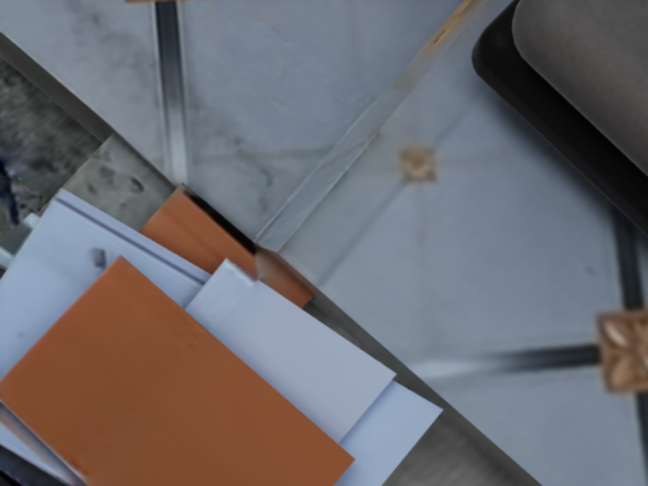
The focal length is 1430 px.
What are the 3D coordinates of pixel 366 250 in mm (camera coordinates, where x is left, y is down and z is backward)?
(-37, 6, -1231)

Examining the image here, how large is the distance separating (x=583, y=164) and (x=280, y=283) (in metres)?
0.280

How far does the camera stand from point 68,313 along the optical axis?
1.173 meters

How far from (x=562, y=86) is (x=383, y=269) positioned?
0.227 m

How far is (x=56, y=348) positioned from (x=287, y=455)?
20.8cm

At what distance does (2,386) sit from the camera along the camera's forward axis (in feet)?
3.800

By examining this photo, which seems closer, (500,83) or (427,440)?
(500,83)

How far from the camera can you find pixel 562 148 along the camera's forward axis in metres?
1.195

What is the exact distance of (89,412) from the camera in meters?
1.159

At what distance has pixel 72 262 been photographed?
1215 mm

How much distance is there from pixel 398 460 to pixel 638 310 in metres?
0.249

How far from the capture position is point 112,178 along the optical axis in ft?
4.223

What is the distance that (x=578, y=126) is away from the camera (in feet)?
3.822

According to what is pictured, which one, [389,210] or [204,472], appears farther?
[389,210]

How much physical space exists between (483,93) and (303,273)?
23.0 cm

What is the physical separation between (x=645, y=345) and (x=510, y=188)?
17.9 centimetres

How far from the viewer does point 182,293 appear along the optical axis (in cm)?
122.0

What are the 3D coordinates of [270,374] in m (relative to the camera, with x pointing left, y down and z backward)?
(0.045, 0.110, -1.197)

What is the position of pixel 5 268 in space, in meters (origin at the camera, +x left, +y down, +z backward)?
(0.274, 0.022, -1.230)

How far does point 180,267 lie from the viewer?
122.6cm
